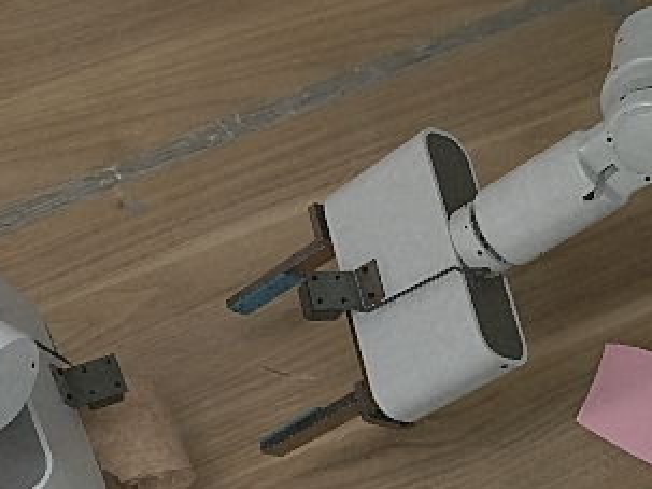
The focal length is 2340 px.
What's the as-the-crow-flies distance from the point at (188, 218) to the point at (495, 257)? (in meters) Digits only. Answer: 0.37
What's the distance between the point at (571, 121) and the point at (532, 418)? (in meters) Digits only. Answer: 0.25
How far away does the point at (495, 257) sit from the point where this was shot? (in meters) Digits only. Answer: 1.43
